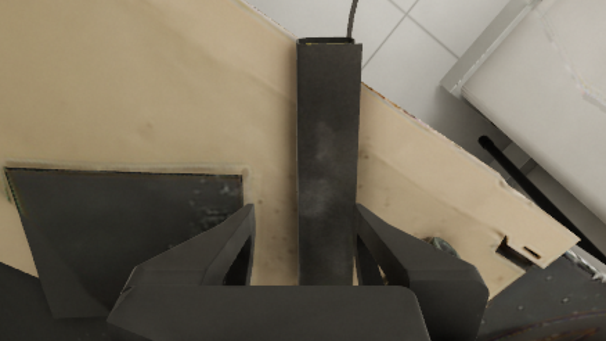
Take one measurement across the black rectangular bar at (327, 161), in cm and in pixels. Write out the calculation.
Real span ≈ 2.7 cm
Edge pixels: (297, 161), (358, 161)
Apparent span = 358 - 297 = 61 px
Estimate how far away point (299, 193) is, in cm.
18.6
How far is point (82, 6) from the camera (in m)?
0.160
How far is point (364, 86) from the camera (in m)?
0.174
